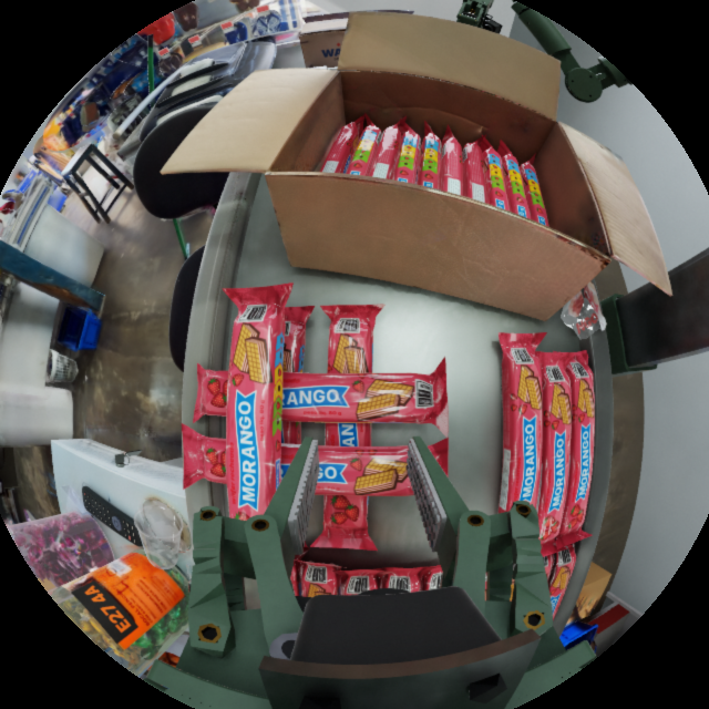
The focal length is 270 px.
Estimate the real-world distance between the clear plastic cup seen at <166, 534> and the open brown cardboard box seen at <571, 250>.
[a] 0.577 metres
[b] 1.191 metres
a

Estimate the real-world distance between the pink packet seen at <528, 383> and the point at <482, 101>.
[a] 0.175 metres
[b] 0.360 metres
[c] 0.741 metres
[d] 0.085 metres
b

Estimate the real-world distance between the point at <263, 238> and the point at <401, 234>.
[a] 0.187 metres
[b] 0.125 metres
a

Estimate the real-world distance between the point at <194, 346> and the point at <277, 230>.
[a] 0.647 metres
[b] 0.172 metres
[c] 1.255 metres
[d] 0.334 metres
b

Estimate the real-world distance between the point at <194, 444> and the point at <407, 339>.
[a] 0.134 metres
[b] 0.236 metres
b

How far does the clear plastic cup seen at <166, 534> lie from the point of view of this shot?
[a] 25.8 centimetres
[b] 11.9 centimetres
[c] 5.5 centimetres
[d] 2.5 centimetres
a

